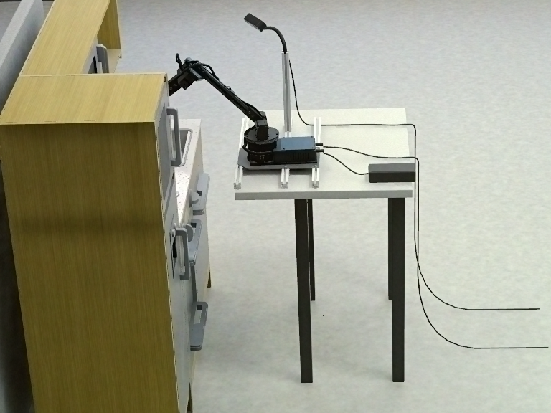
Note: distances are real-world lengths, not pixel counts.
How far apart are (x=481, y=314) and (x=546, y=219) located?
0.672 meters

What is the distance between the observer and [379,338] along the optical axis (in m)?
4.682

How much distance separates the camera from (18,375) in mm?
4221

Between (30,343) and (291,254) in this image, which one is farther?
(291,254)

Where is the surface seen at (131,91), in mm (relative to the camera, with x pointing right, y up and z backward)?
(-360, 288, -3800)

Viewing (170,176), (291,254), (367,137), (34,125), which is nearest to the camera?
(34,125)

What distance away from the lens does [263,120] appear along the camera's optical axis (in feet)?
13.840

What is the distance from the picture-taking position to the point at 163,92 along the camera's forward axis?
3.820 m

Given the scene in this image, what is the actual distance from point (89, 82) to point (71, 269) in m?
0.478

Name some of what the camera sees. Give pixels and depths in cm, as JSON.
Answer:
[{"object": "grey door", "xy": [166, 173], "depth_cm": 385.6}]

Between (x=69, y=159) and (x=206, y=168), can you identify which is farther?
(x=206, y=168)

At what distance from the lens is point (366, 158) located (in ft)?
14.181

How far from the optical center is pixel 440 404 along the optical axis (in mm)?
4366

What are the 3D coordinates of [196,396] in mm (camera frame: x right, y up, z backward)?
(-230, -558, -4447)

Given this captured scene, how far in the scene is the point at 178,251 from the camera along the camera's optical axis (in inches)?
160.71

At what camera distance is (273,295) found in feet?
16.172

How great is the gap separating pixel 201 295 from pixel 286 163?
0.648 m

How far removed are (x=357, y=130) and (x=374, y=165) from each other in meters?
0.306
